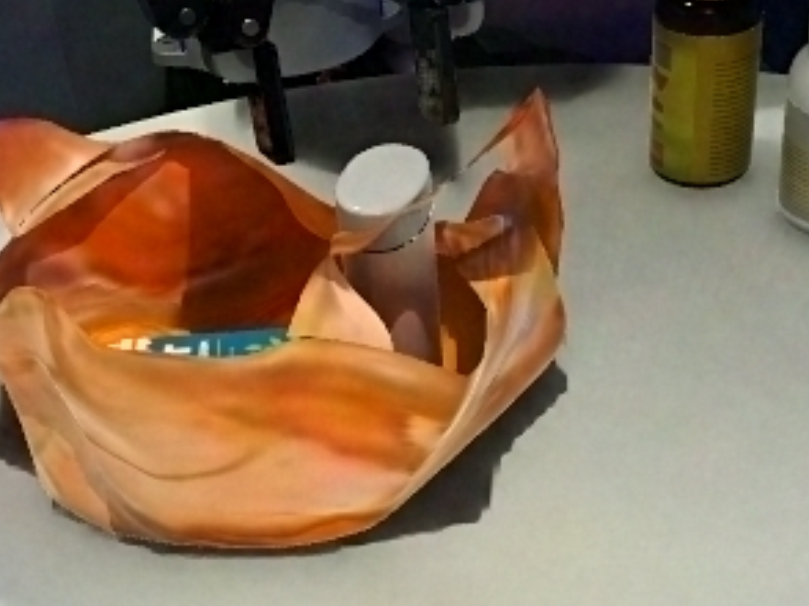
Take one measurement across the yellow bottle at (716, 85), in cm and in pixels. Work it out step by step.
True size: about 4.8 cm
Endpoints: (652, 84), (756, 87)
Size in the image = sqrt((756 - 652)^2 + (87 - 84)^2) = 104 px
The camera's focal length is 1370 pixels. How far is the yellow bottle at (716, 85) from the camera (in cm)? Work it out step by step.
Distance = focal length * true size / size in the image = 1370 * 4.8 / 104 = 63.2 cm
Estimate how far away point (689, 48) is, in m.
0.62
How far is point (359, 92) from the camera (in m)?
0.77
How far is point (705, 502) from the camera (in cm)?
49.5
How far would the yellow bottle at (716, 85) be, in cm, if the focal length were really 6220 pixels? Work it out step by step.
Distance = focal length * true size / size in the image = 6220 * 4.8 / 104 = 287.1 cm
